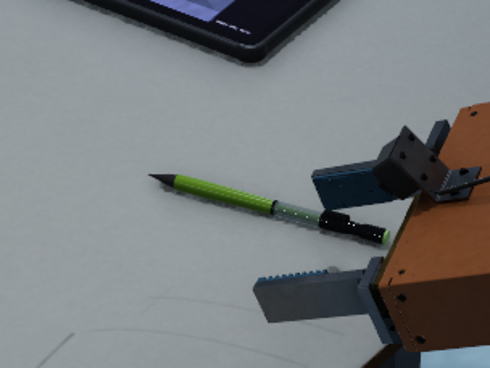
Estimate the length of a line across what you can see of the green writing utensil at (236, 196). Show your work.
Actual size ≈ 14.9 cm
Endpoints: (150, 174), (389, 236)
Size in pixels = √((389 − 150)² + (236 − 174)²) = 247 px
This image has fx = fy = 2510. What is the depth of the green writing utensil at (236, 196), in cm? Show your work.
Depth = focal length × actual size ÷ size in pixels = 2510 × 14.9 ÷ 247 = 151.4 cm
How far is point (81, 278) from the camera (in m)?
1.41
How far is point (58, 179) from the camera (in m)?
1.48
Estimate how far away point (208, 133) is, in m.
1.51
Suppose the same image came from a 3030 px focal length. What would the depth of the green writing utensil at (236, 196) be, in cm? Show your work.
Depth = focal length × actual size ÷ size in pixels = 3030 × 14.9 ÷ 247 = 182.8 cm
